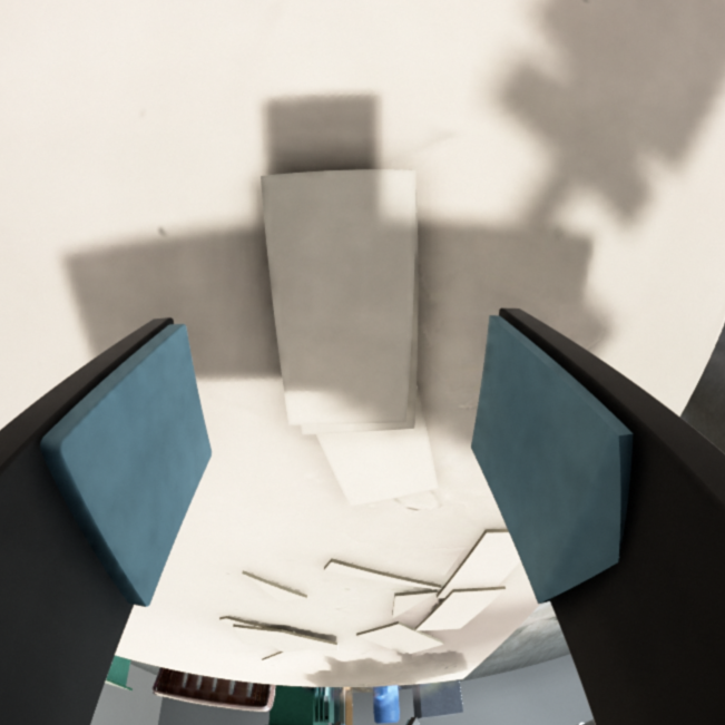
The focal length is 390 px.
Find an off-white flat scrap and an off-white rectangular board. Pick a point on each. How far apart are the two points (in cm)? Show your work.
Off-white flat scrap: at (293, 642), depth ≈ 23.7 cm
Off-white rectangular board: at (336, 329), depth ≈ 10.1 cm
Difference across the image ≈ 20.7 cm
Depth difference = 23.7 - 10.1 = 13.6 cm
Total distance = √(difference across the image² + depth difference²) = √(20.7² + 13.6²) = 24.8 cm
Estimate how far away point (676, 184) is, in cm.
7.7
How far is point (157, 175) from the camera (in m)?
0.083
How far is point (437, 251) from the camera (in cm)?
9.6
